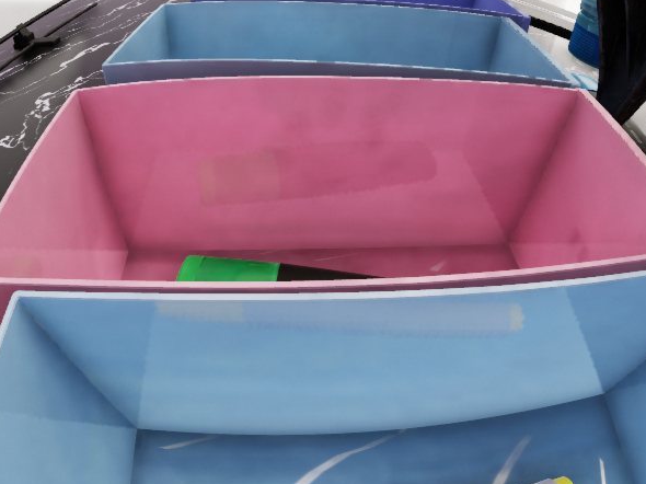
### Compute the depth of point [485, 289] in camera coordinates. Use cm.
6.9 centimetres

### Could you check which is nearer to the camera, point [157, 176] or point [72, 289]?
point [72, 289]

### So how far away from us is point [470, 301] in this picture, in cm?
7.0 centimetres

### Which one is more distant from the lens: point [102, 212] or point [403, 302]?
point [102, 212]

### Could you check if point [624, 103] is closer to the camera than 7 centimetres? Return a boolean.
false

### Tell me the distance between point [72, 289] and point [485, 289]. Use cm.
7.1 centimetres

